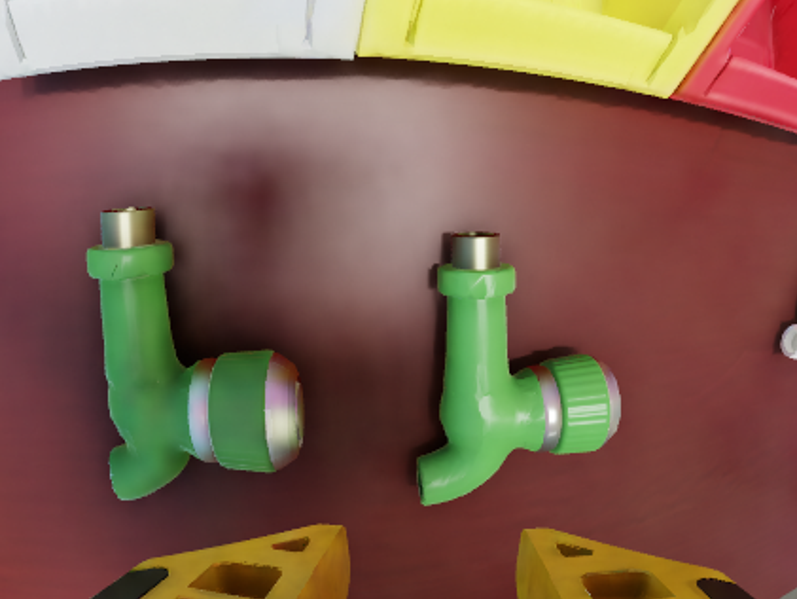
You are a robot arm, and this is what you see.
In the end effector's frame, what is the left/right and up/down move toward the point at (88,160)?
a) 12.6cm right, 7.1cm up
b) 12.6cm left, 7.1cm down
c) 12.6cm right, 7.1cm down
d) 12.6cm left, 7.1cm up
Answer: d
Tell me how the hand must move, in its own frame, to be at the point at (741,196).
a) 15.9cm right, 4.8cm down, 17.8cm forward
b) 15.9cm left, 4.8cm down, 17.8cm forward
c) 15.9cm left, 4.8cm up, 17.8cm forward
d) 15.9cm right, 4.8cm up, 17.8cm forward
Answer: d
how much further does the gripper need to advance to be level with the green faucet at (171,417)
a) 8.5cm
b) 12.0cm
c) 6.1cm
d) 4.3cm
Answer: c
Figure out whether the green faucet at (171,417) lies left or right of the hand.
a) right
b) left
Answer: b
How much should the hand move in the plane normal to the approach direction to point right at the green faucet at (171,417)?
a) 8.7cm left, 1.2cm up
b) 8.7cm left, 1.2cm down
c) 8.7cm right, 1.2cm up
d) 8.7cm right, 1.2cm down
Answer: b
